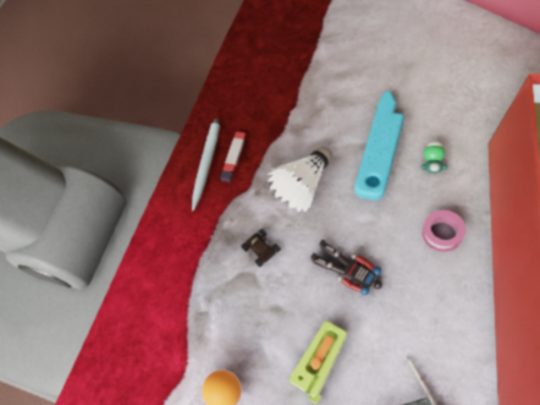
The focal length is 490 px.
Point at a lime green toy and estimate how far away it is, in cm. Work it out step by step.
Pixel: (304, 376)
Endpoints: (303, 391), (341, 329)
Apparent size = sqrt((341 - 303)**2 + (391 - 329)**2) = 73 px
Actual size ~ 7.2 cm
Depth = focal length * actual size / apparent size = 490 * 7.2 / 73 = 48.3 cm
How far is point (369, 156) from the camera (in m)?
0.579
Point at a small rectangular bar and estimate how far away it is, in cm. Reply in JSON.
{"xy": [232, 152], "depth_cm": 62.9}
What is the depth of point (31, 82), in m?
1.550
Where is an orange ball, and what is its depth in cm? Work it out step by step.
Pixel: (229, 390)
Endpoints: (204, 381), (239, 399)
Apparent size = sqrt((239 - 204)**2 + (399 - 381)**2) = 39 px
Actual size ~ 3.8 cm
Depth = focal length * actual size / apparent size = 490 * 3.8 / 39 = 47.7 cm
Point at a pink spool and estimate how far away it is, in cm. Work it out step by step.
Pixel: (431, 220)
Endpoints: (443, 210), (443, 252)
Apparent size = 252 - 210 = 42 px
Actual size ~ 4.5 cm
Depth = focal length * actual size / apparent size = 490 * 4.5 / 42 = 52.5 cm
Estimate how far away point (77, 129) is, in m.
1.061
